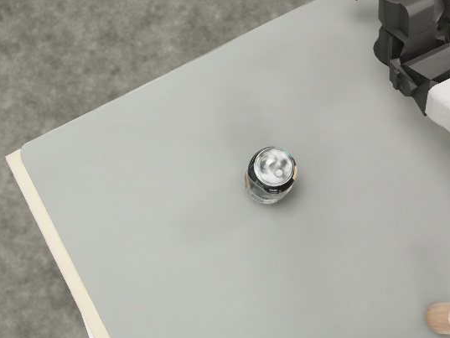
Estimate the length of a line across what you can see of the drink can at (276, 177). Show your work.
Actual size ~ 6.6 cm
Edges: (248, 166), (293, 184)
Size in pixels = sqrt((293 - 248)**2 + (184 - 166)**2) = 48 px
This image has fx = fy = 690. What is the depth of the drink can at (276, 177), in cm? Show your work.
Distance from the camera = focal length * actual size / size in pixels = 690 * 6.6 / 48 = 94.9 cm
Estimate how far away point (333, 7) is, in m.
1.106
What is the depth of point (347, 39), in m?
1.094
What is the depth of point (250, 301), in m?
1.027
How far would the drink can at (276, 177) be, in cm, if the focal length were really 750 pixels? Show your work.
Distance from the camera = focal length * actual size / size in pixels = 750 * 6.6 / 48 = 103.1 cm
